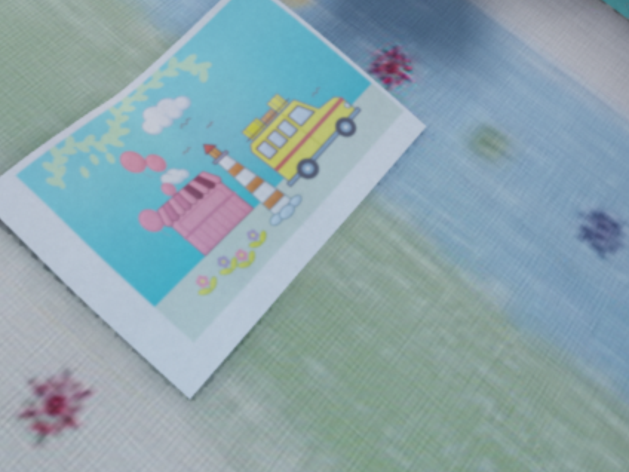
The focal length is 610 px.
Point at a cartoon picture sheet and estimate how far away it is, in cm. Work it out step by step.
Location: (193, 150)
Opposite edges: (81, 298), (321, 34)
Span in pixels = sqrt((321 - 81)^2 + (298 - 34)^2) = 357 px
True span ≈ 15.0 cm
Depth = focal length * true span / span in pixels = 610 * 15.0 / 357 = 25.6 cm
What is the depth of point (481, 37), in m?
0.30
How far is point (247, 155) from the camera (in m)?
0.26
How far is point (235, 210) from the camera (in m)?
0.25
